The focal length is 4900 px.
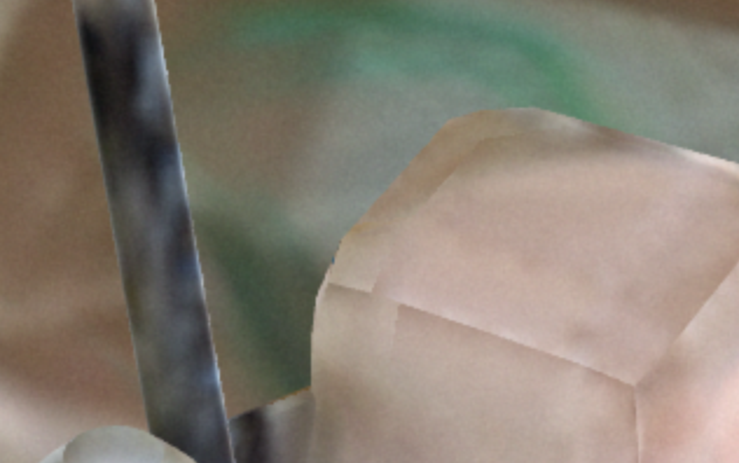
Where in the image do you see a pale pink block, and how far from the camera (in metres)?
(644, 410), 0.448 metres

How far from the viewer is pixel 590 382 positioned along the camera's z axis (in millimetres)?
448

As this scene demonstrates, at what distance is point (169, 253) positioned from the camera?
44.9 centimetres

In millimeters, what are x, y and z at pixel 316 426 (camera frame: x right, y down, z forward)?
(-5, 19, 469)

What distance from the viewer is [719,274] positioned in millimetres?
462

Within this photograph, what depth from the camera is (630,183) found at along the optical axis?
0.472 meters

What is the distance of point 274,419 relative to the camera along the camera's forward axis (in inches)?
18.32

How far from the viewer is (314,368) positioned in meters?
0.467

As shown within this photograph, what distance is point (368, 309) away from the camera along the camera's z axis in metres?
0.459

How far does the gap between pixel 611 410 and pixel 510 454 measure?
0.011 metres

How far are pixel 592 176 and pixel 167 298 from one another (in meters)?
0.048

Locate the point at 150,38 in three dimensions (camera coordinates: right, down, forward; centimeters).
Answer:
(-2.0, -1.8, 44.5)

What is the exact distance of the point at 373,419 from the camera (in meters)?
0.461
